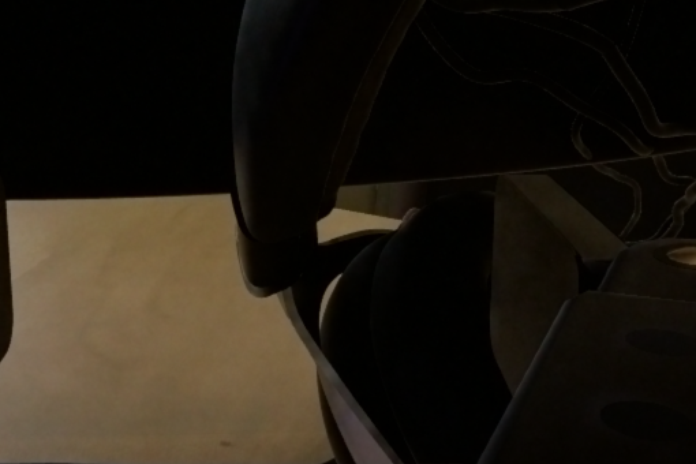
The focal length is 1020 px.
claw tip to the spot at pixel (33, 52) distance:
0.22m.
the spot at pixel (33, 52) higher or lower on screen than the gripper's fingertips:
Higher.
